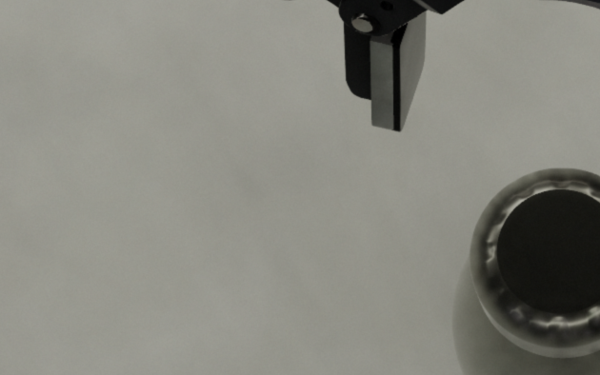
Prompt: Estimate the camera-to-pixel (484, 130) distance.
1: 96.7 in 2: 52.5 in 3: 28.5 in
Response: 3

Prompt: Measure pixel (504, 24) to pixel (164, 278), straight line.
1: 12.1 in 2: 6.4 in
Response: 2

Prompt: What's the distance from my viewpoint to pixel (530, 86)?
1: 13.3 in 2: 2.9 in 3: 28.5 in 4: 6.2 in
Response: 3

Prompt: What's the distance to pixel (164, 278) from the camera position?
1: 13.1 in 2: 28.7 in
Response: 2

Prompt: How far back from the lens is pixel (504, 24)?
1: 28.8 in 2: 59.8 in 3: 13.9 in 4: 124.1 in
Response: 1

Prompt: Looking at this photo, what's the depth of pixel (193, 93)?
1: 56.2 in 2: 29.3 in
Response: 2

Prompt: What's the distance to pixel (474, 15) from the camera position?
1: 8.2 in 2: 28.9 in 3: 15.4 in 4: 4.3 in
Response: 2

